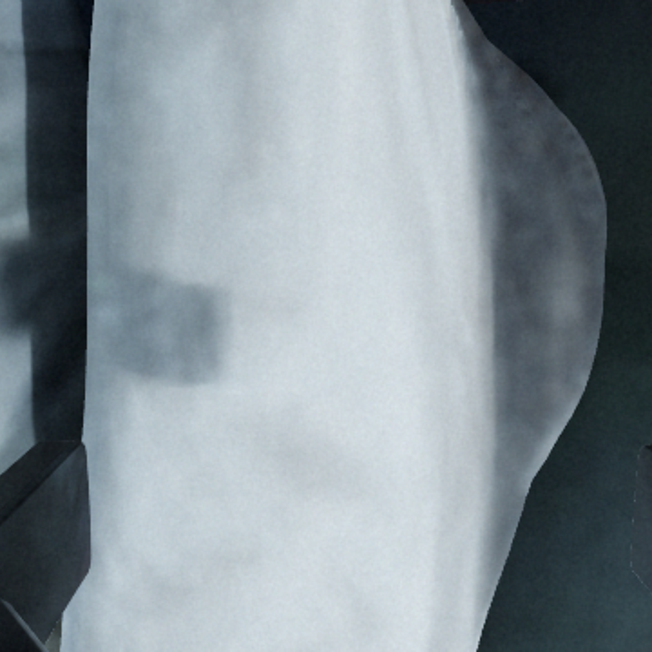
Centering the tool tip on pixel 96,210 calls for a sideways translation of 6 centimetres left.
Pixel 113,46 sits 11 centimetres from the gripper's fingertips.
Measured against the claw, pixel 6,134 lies left.
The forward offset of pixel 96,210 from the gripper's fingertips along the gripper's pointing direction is 5 centimetres.
